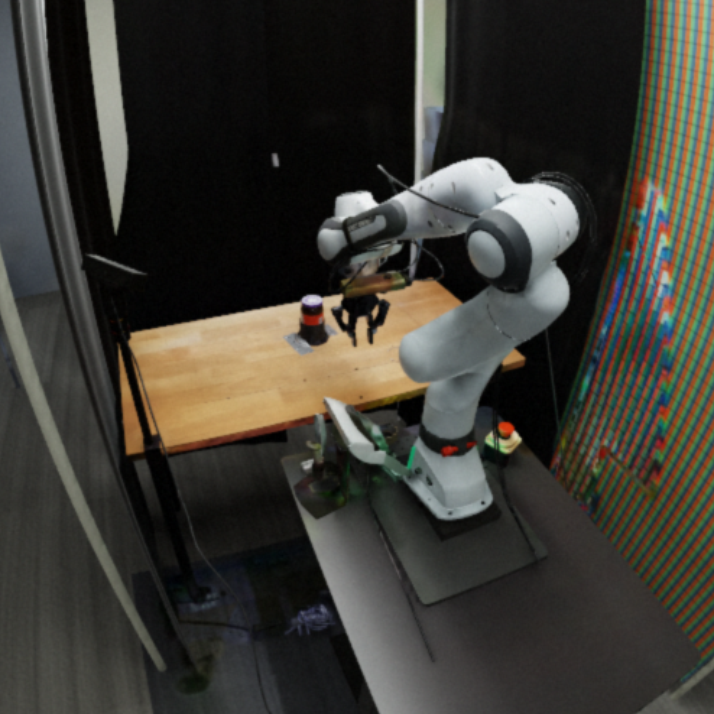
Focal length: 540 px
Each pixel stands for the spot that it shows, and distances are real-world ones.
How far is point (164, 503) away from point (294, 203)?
roughly 3.9 feet
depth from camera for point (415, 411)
roughly 7.8 feet
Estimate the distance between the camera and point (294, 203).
roughly 6.6 feet
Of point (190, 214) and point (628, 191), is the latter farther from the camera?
no
